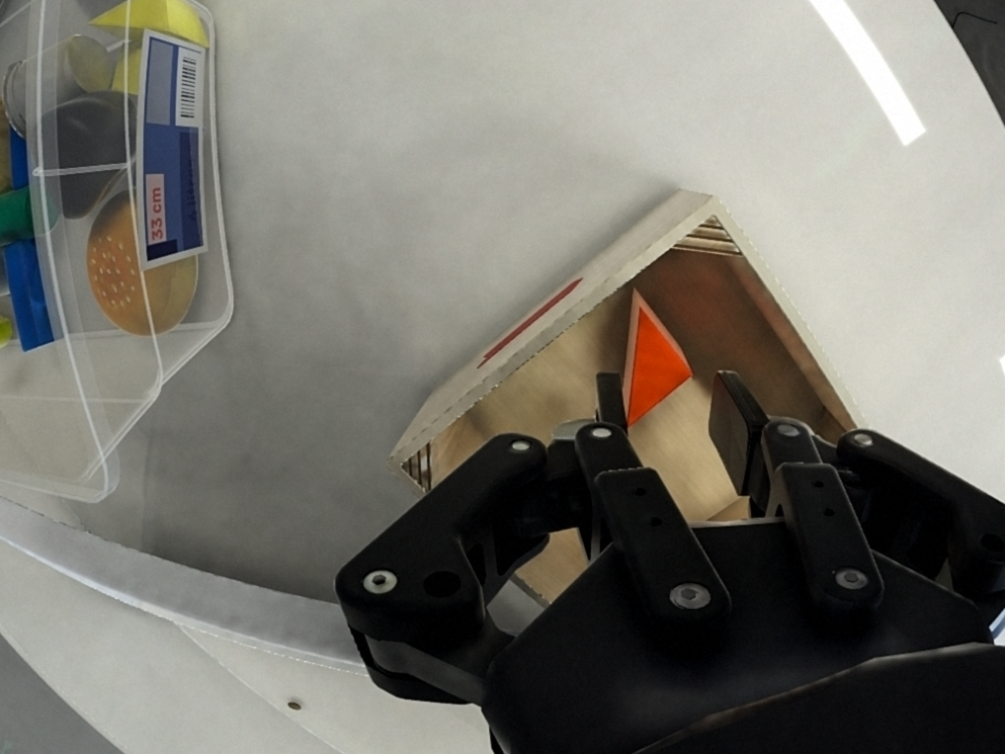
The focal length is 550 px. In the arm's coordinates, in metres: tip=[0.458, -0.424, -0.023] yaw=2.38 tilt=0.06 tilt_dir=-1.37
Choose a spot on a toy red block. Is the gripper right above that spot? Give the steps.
Toy red block: at (648, 372)
Spot straight below the gripper: (656, 379)
Offset right in the picture ≈ -0.003 m
Offset up in the picture ≈ 0.003 m
Picture right, in the arm's axes = (cos(yaw), sin(yaw)) = (cos(2.38), sin(2.38)) = (-0.724, 0.690)
Picture up, in the arm's axes = (-sin(yaw), cos(yaw)) = (-0.690, -0.724)
Move = offset right × picture right + offset up × picture up = -0.003 × (-0.724, 0.690) + 0.003 × (-0.690, -0.724) = (0.000, -0.004) m
Goal = tip + move = (0.458, -0.424) + (0.000, -0.004) = (0.458, -0.428) m
Length of the move = √(0.000² + (-0.004)²) = 0.004 m
Lined up (within 0.02 m)? 0.004 < 0.02, so yes
